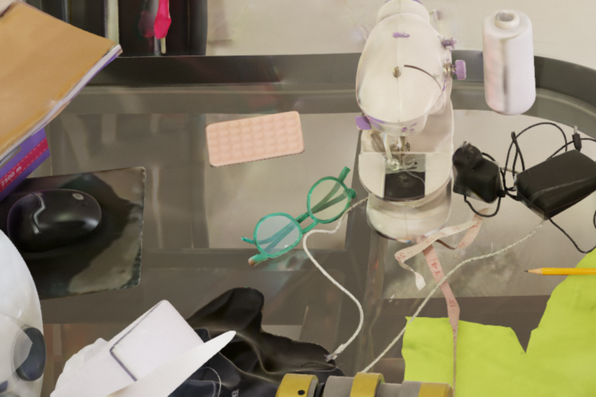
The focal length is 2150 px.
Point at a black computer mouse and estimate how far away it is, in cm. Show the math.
Location: (57, 213)
Edge pixels: (7, 226), (101, 211)
Span in the image = √((101 − 7)² + (226 − 211)²) = 95 px
True span ≈ 9.5 cm
Depth = focal length × true span / span in the image = 2150 × 9.5 / 95 = 215.0 cm
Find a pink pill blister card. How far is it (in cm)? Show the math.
Location: (235, 147)
Edge pixels: (206, 146), (301, 131)
Span in the image = √((301 − 206)² + (146 − 131)²) = 96 px
True span ≈ 10.1 cm
Depth = focal length × true span / span in the image = 2150 × 10.1 / 96 = 226.2 cm
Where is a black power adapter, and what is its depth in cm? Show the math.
Location: (572, 177)
Edge pixels: (521, 202), (594, 161)
Span in the image = √((594 − 521)² + (202 − 161)²) = 84 px
True span ≈ 8.8 cm
Depth = focal length × true span / span in the image = 2150 × 8.8 / 84 = 225.2 cm
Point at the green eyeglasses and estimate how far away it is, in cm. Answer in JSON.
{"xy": [321, 201], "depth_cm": 217.4}
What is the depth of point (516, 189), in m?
2.176
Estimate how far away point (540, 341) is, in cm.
203.8
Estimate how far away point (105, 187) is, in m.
2.236
